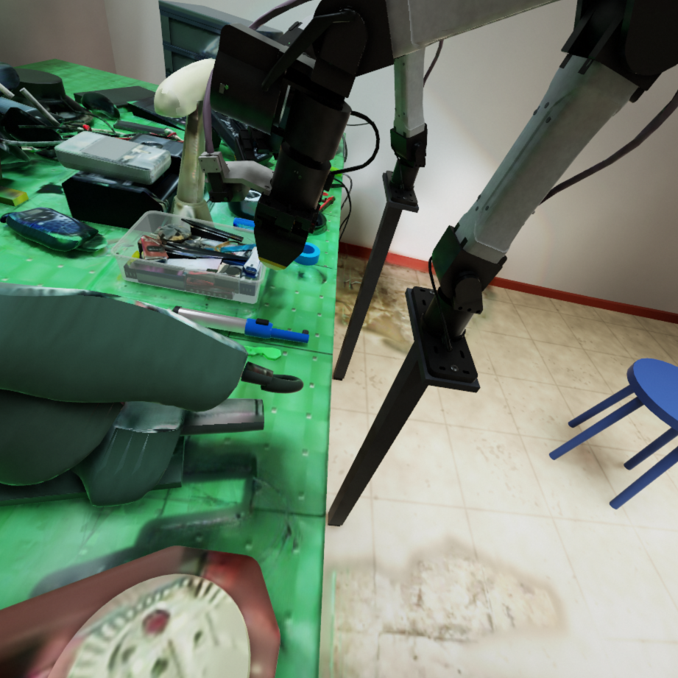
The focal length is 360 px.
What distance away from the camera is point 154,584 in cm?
24.1

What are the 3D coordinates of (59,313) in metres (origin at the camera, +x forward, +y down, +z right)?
(0.229, -0.017, -0.178)

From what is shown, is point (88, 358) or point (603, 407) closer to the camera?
point (88, 358)

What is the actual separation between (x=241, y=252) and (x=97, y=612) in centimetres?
46.7

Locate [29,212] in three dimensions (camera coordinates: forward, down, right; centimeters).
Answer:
(53.0, -18.6, -45.2)

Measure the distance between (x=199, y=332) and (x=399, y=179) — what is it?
0.830 metres

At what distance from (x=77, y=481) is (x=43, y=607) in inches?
3.92

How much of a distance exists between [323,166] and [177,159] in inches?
17.34

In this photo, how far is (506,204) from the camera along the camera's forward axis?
0.396 meters

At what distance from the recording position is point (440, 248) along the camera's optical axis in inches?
18.86

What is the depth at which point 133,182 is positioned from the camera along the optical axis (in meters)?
0.575

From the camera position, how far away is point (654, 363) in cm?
127.6

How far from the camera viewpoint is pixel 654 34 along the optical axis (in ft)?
0.921

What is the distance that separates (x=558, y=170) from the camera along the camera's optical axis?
0.371 meters

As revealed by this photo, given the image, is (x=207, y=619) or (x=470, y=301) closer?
(x=207, y=619)

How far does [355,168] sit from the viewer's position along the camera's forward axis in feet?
1.300

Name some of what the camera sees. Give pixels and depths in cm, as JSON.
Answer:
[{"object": "clear plastic parts box", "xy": [186, 278], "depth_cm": 50.1}, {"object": "grey plastic case", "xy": [132, 167], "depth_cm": 55.3}, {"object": "blue handheld radio", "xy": [51, 220], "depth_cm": 52.3}]
